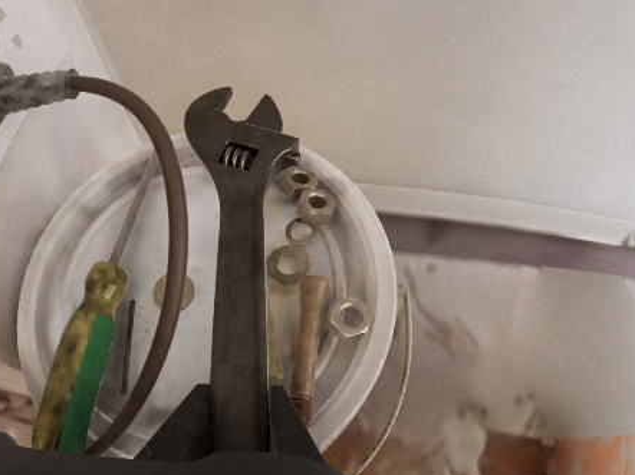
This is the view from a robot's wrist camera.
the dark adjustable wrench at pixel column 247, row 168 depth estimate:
180 mm
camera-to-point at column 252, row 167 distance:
177 mm
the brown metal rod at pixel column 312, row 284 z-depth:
180 mm
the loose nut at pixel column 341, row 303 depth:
179 mm
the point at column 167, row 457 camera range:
99 mm
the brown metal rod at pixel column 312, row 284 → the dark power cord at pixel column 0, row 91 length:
147 mm
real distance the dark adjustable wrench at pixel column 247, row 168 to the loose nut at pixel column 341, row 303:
66 mm
